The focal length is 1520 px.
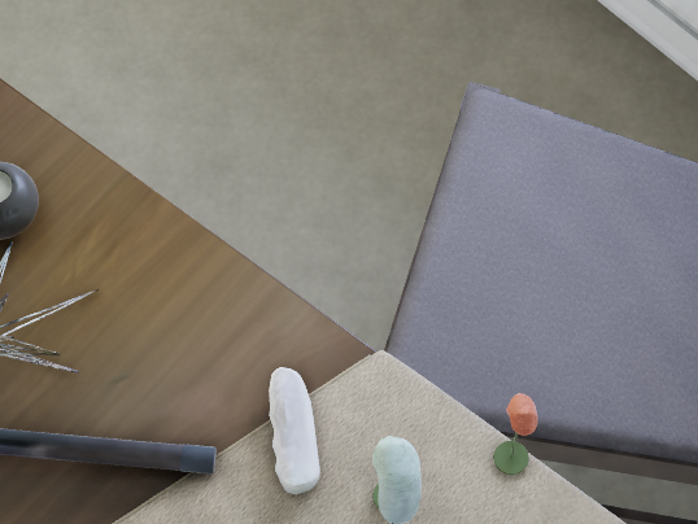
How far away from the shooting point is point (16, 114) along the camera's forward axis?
1559 millimetres

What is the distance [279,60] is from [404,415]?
1220 millimetres

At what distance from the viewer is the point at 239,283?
1.468m

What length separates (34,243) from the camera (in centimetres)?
149.1

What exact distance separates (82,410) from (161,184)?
102.5cm

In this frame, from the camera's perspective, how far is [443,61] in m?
2.502

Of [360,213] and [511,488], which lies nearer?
[511,488]

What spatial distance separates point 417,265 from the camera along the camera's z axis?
1.842 metres

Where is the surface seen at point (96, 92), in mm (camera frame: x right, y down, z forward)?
(-412, -276, 2480)

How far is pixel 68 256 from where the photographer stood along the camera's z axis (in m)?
1.484

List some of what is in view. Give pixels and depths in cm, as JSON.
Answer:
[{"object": "chair", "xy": [631, 318], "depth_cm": 179.7}, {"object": "long black pole", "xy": [48, 445], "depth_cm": 136.1}]

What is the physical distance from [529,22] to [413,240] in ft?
1.495

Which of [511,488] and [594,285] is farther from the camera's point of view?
[594,285]

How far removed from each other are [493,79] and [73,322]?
3.944ft

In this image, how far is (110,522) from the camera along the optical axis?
136.2cm

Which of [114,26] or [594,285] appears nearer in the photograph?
[594,285]

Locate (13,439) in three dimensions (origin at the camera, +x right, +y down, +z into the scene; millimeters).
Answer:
(-302, 159, 1361)

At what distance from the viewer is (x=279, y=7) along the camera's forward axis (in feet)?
8.379
